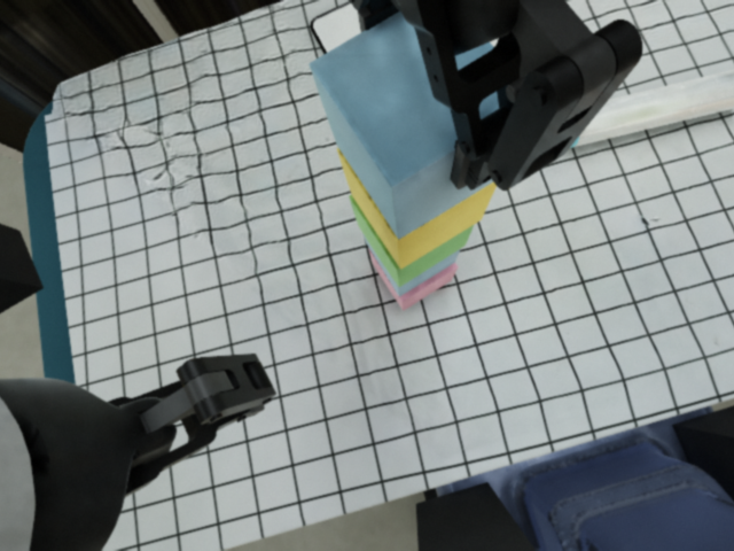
Q: Say the depth of the pink foam cube at <414, 295>.
Options: 159.0 centimetres | 45.6 centimetres | 104.9 centimetres | 69.2 centimetres
A: 45.6 centimetres
Q: the depth at the plastic wrap roll at <728, 90>?
Options: 49.1 centimetres | 105.0 centimetres
A: 49.1 centimetres
Q: What is the distance between the camera and the spot at pixel <174, 201>?
Options: 57.6 centimetres | 234.3 centimetres | 146.8 centimetres | 92.0 centimetres
A: 57.6 centimetres
Q: Which is the closer of the two, the spot at pixel <135, 36> or the spot at pixel <108, 496>?
Options: the spot at pixel <135, 36> | the spot at pixel <108, 496>
A: the spot at pixel <108, 496>
Q: does the camera sit more than 30 centimetres from the spot at pixel <505, 423>
Options: No | Yes
A: Yes
